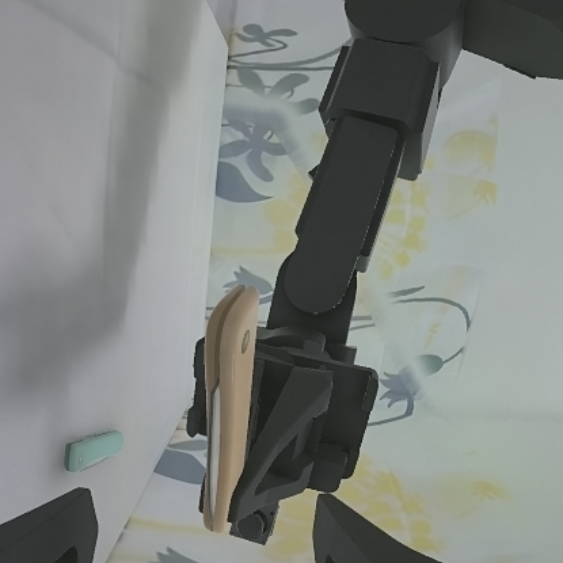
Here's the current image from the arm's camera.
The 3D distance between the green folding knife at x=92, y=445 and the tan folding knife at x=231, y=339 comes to 9.3 in.
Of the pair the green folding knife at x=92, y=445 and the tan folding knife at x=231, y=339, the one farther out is the green folding knife.
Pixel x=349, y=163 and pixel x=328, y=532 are 10.3 in apart.
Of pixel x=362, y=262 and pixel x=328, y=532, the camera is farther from pixel x=362, y=262.
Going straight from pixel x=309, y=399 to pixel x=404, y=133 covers 8.7 in.
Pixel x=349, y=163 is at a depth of 11.6 in.
